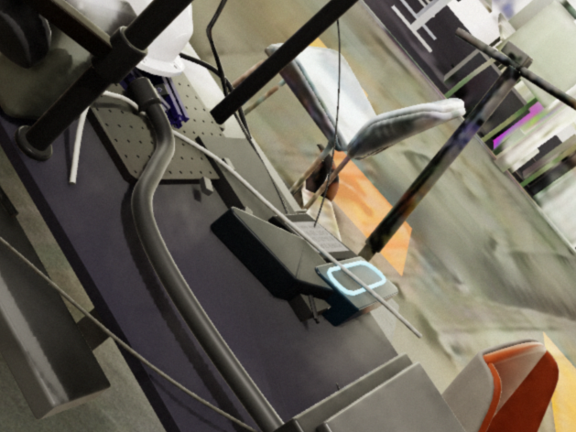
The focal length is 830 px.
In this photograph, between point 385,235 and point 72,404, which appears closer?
point 72,404

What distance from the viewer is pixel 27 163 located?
92.0 centimetres

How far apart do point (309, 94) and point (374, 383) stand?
1614mm

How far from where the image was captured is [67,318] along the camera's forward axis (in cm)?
100.1

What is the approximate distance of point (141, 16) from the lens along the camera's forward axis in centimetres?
84.9

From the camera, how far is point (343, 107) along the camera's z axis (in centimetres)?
277.0

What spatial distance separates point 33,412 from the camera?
91.6 cm

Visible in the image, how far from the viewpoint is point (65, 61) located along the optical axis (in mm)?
898

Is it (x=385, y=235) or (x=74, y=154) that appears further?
(x=385, y=235)

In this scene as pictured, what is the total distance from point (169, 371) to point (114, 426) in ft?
3.813

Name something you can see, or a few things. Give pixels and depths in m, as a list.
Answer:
- thin grey rod [396,314]: 1.288 m

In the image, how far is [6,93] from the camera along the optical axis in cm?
92.4

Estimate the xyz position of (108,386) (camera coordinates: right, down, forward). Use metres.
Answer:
(-0.214, 0.204, 0.986)

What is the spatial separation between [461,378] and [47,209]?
106.3 cm

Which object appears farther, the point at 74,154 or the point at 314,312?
the point at 314,312

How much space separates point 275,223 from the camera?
1238mm

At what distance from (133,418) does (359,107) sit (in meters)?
1.375

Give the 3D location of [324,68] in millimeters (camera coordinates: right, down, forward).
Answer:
(126, -510, 2850)
